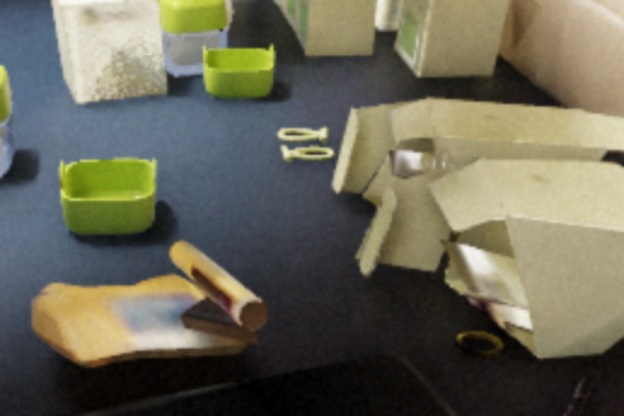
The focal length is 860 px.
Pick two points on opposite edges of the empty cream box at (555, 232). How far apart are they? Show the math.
True size ≈ 8.1 cm
Opposite edges: (509, 333), (588, 162)
Apparent size = sqrt((588 - 509)^2 + (333 - 162)^2) = 188 px
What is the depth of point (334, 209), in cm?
43.6
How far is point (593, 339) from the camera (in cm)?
32.4
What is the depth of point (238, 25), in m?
0.711
